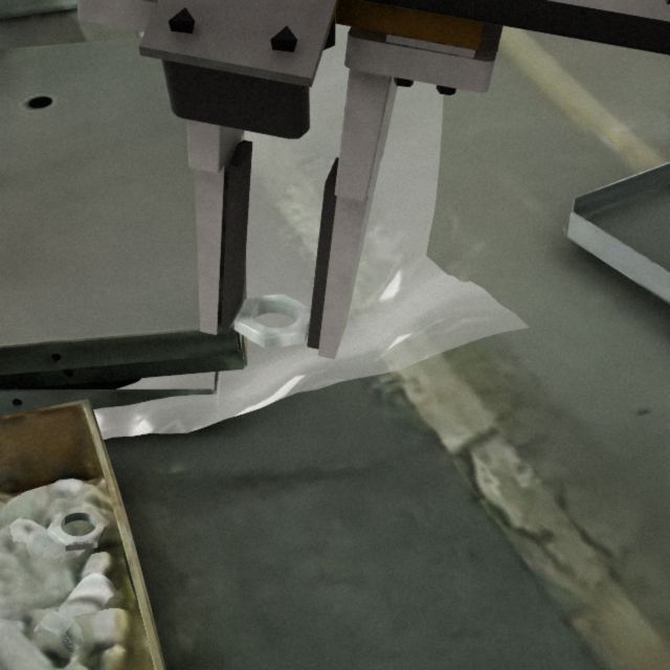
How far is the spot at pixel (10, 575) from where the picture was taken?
Close to 0.345 m.

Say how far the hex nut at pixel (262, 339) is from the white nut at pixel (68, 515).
Close to 0.139 m.

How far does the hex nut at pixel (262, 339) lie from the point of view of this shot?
0.255 m from the camera.

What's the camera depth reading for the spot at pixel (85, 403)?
It's roughly 0.371 m from the lens.

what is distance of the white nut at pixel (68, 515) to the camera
Close to 0.360 m.

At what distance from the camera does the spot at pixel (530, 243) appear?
The depth is 0.521 m.

